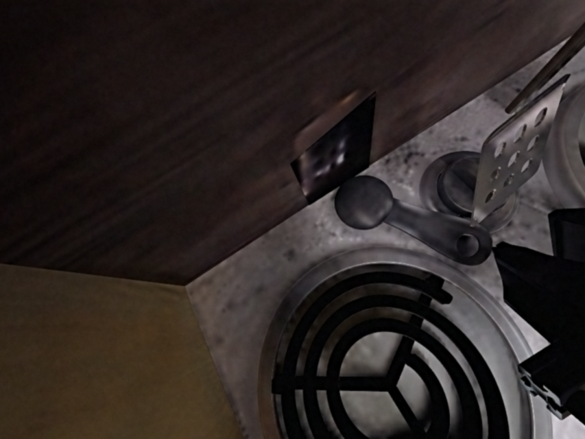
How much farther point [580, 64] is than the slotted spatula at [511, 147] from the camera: 0.090 metres.
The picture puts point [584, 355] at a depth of 0.064 metres.
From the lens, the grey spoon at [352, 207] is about 0.151 metres away.
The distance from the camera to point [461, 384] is 0.104 metres.
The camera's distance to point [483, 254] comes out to 0.127 metres.
